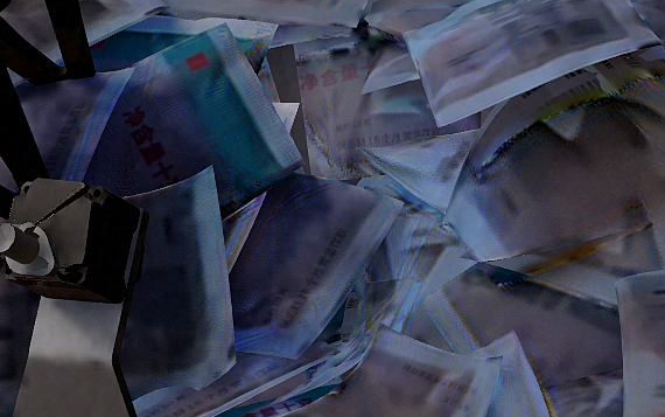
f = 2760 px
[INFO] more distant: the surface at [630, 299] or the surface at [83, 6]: surface at [83, 6]
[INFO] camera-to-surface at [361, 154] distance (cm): 102.7
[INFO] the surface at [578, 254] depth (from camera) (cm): 95.7
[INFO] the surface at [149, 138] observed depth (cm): 101.1
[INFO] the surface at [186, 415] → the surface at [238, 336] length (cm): 3.8
